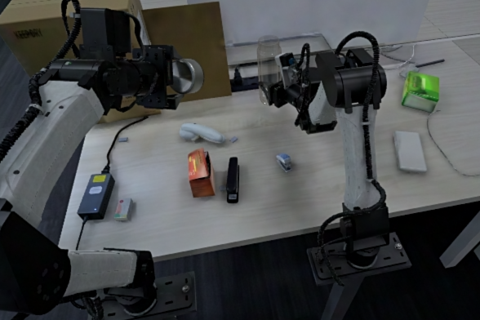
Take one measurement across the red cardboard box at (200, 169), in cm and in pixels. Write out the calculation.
Actual size ≈ 12.4 cm
Endpoints: (200, 148), (202, 196)
Apparent size = √((202 - 200)² + (196 - 148)²) = 48 px
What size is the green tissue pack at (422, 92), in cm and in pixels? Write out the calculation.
Actual size ≈ 11.2 cm
Endpoints: (403, 88), (439, 96)
Apparent size = √((439 - 403)² + (96 - 88)²) = 37 px
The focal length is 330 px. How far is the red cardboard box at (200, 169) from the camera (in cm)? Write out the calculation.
Distance from the camera = focal length · actual size / apparent size = 330 · 12.4 / 48 = 85.2 cm
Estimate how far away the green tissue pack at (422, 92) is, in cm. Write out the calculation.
Distance from the camera = focal length · actual size / apparent size = 330 · 11.2 / 37 = 99.9 cm
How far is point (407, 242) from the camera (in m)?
1.533
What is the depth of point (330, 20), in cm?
104.5
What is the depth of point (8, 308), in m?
0.312
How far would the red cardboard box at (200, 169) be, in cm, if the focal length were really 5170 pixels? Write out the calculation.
Distance from the camera = focal length · actual size / apparent size = 5170 · 12.4 / 48 = 1335.6 cm
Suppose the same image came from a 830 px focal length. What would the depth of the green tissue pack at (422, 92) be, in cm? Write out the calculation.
Distance from the camera = focal length · actual size / apparent size = 830 · 11.2 / 37 = 251.2 cm
